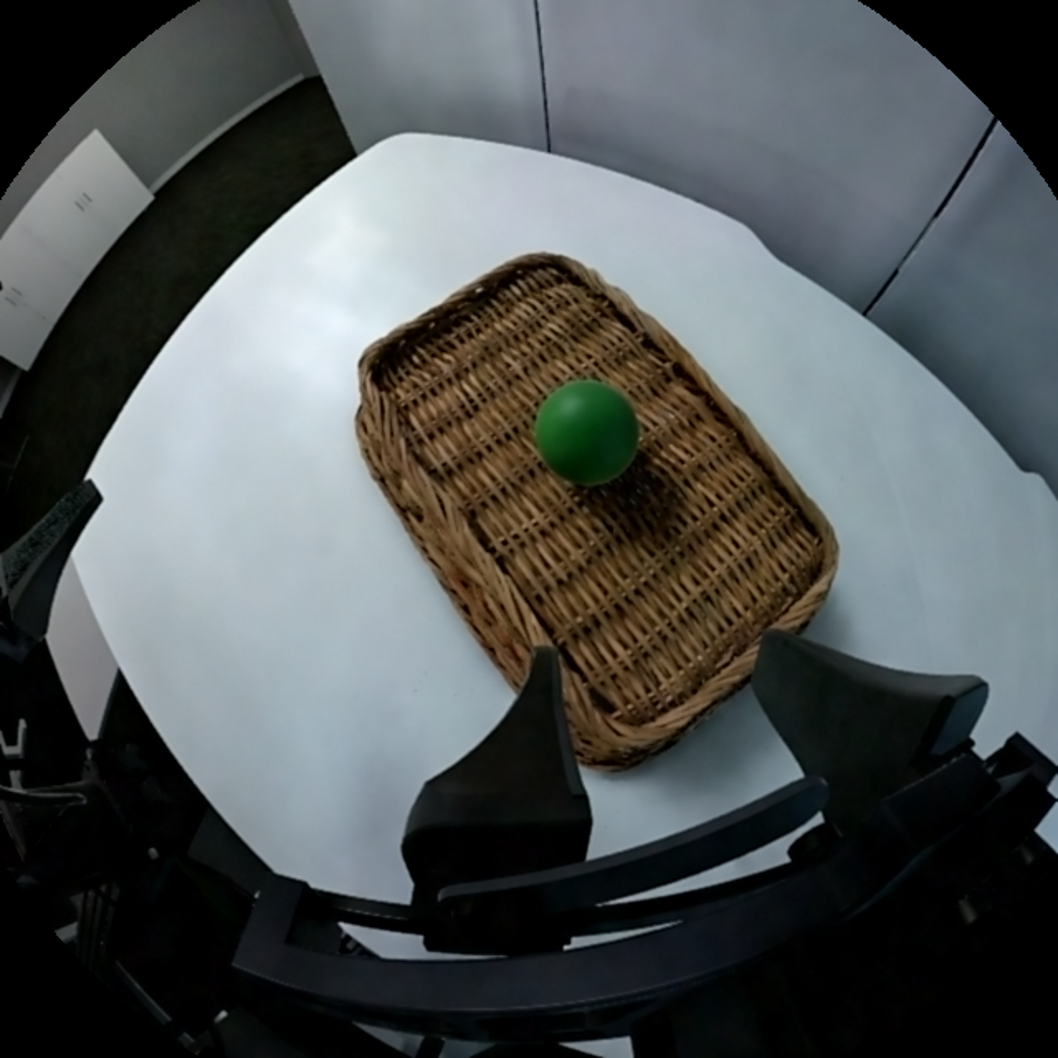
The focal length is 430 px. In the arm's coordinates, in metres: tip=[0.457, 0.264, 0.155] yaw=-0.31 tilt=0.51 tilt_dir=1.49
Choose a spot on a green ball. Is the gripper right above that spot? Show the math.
Green ball: at (581, 437)
Spot straight below the gripper: (634, 652)
Offset right in the image ~ -0.022 m
Offset up in the image ~ 0.080 m
Image right, in the arm's axes = (cos(yaw), sin(yaw)) = (cos(-0.31), sin(-0.31)) = (0.952, -0.305)
Image up, in the arm's axes = (-sin(yaw), cos(yaw)) = (0.305, 0.952)
Move = offset right * image right + offset up * image up = -0.022 * (0.952, -0.305) + 0.080 * (0.305, 0.952) = (0.003, 0.083) m
Goal = tip + move = (0.457, 0.264) + (0.003, 0.083) = (0.460, 0.347) m
Length of the move = sqrt(0.003**2 + 0.083**2) = 0.083 m
Lined up (within 0.02 m)? 0.083 >= 0.02, so no
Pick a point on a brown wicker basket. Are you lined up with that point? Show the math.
Brown wicker basket: at (518, 490)
Spot straight below the gripper: (634, 652)
Offset right in the image ~ -0.050 m
Offset up in the image ~ 0.075 m
Image right, in the arm's axes = (cos(yaw), sin(yaw)) = (cos(-0.31), sin(-0.31)) = (0.952, -0.305)
Image up, in the arm's axes = (-sin(yaw), cos(yaw)) = (0.305, 0.952)
Move = offset right * image right + offset up * image up = -0.050 * (0.952, -0.305) + 0.075 * (0.305, 0.952) = (-0.025, 0.087) m
Goal = tip + move = (0.457, 0.264) + (-0.025, 0.087) = (0.432, 0.351) m
Length of the move = sqrt((-0.025)**2 + 0.087**2) = 0.091 m
Lined up (within 0.02 m)? 0.091 >= 0.02, so no
